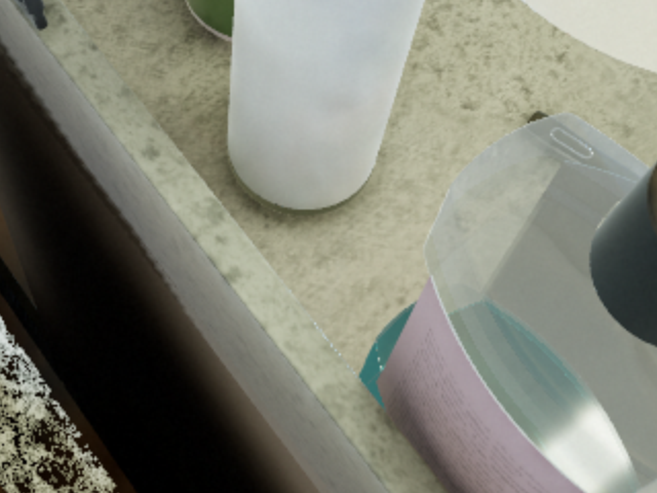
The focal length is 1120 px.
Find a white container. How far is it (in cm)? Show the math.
Pixel: (354, 13)
Edge pixels: (234, 5), (420, 15)
Size in pixels = √((420 − 234)² + (15 − 5)²) = 186 px
Physical size ≈ 7.1 cm
Distance = focal length × physical size / size in pixels = 1120 × 7.1 / 186 = 42.8 cm
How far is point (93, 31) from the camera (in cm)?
57.9
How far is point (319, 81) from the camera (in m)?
0.428
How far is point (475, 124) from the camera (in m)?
0.569
